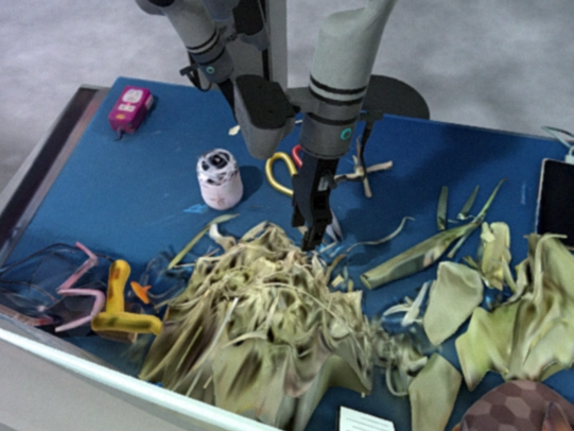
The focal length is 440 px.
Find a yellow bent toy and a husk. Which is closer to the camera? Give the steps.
Yellow bent toy: at (145, 324), depth ≈ 62.8 cm
Husk: at (429, 423), depth ≈ 56.9 cm
Depths: 56.9 < 62.8
Closer: husk
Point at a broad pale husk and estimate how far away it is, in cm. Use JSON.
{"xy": [465, 287], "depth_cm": 65.0}
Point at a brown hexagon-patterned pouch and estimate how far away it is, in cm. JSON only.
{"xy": [515, 420], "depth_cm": 49.9}
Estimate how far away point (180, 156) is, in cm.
85.9
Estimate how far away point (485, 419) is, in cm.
50.2
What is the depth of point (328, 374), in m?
0.600
